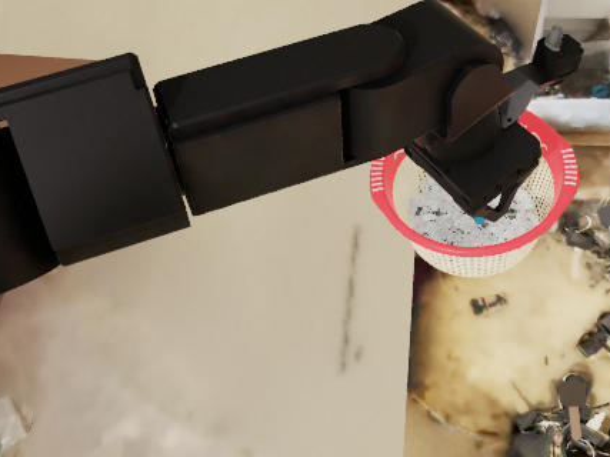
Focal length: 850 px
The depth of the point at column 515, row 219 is 72 cm.
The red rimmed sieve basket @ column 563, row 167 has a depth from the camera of 66 cm.
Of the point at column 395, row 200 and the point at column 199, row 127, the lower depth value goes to the point at column 199, row 127.
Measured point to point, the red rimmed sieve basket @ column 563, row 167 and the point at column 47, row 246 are 40 cm apart.
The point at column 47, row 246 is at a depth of 49 cm.
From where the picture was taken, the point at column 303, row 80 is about 49 cm away.
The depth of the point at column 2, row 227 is 46 cm.
